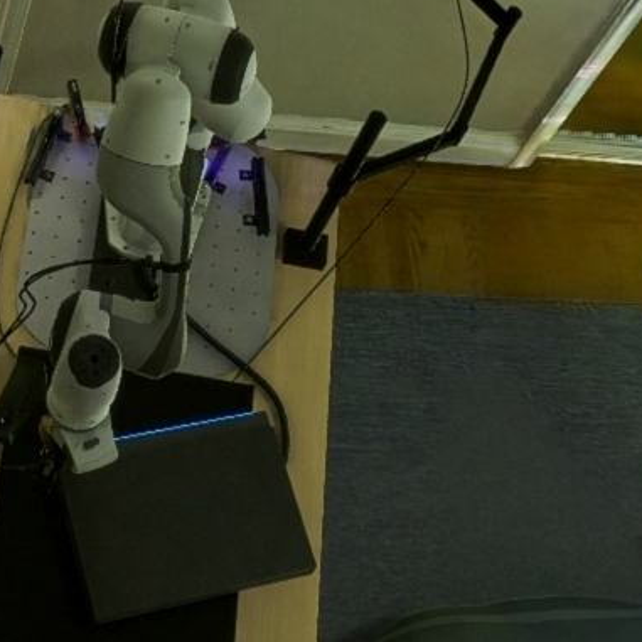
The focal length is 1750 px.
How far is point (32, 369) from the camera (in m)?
2.45
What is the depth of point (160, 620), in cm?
252.9
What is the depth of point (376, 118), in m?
2.69
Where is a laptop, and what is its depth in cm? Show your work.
Pixel: (123, 529)
Endpoints: (71, 539), (293, 488)
Size in the image = sqrt((293 - 71)^2 + (539 - 488)^2) = 228 px
Real size ≈ 34.7 cm
Depth = focal length * real size / size in the image = 1750 * 34.7 / 228 = 266.3 cm
